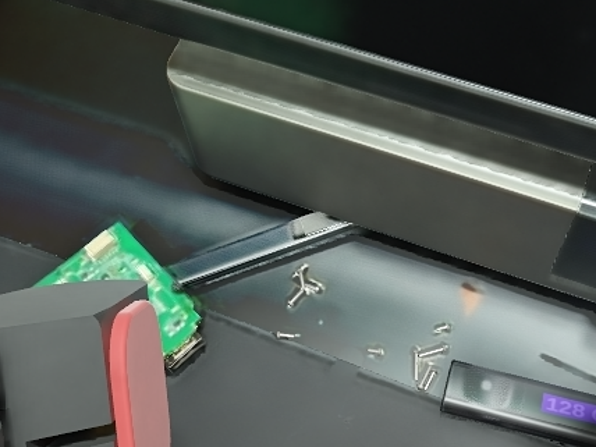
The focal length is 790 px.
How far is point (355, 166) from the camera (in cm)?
27.4
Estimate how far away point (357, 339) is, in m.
0.304
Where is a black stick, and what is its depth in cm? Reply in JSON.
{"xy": [518, 394], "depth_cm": 28.6}
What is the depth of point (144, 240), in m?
0.320
